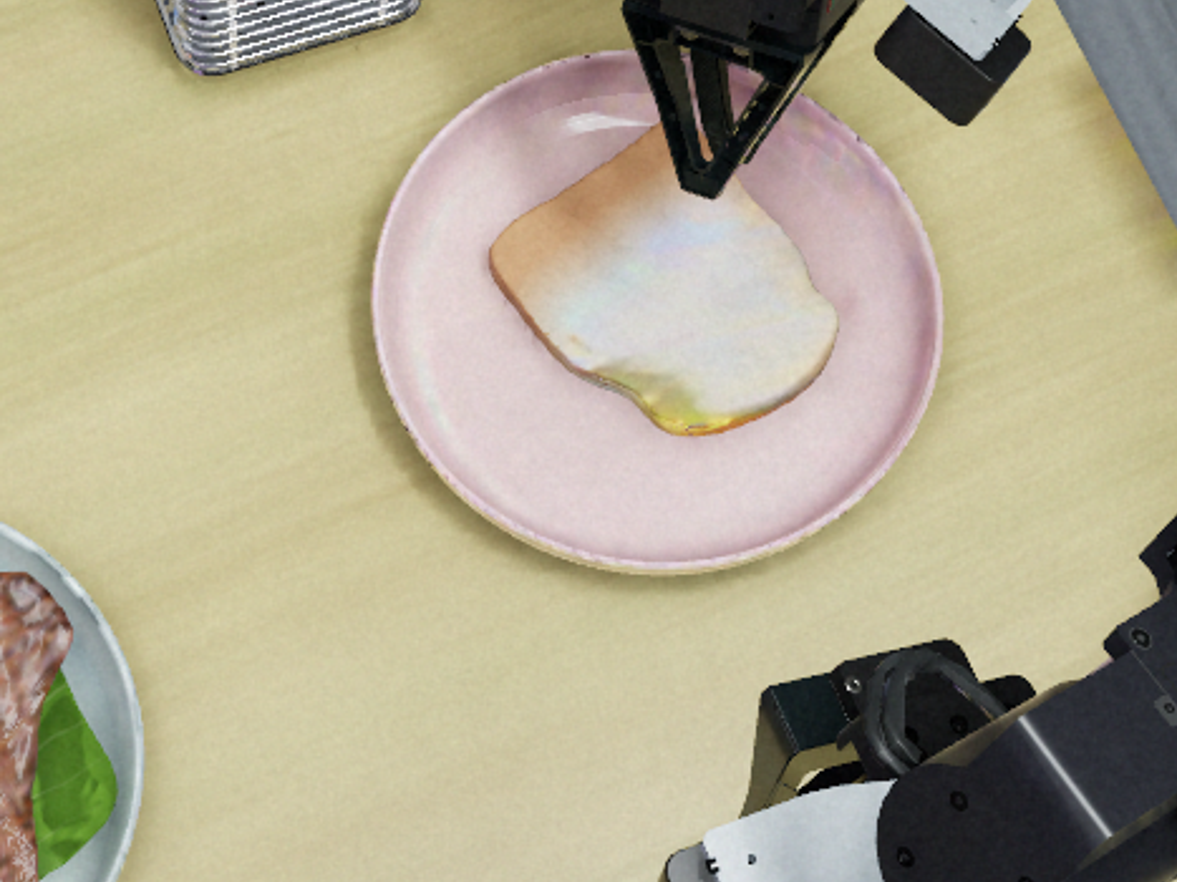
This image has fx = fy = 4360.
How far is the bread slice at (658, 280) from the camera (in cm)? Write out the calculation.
Actual size: about 11.5 cm
Endpoints: (579, 179), (763, 415)
Apparent size = sqrt((763 - 579)^2 + (415 - 179)^2) = 299 px
Depth = focal length * actual size / apparent size = 4360 * 11.5 / 299 = 167.7 cm
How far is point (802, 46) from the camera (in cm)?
147.0
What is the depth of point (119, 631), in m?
1.568
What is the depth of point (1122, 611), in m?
1.628
